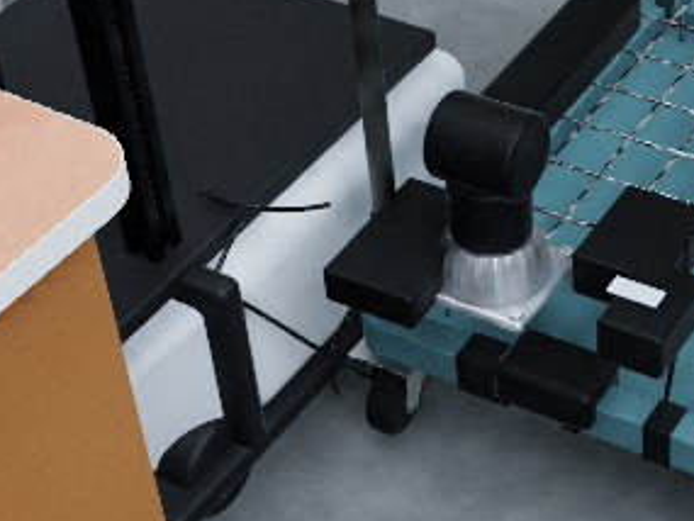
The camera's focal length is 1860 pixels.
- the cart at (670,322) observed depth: 1.64 metres
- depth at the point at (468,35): 2.58 metres
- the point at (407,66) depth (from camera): 2.03 metres
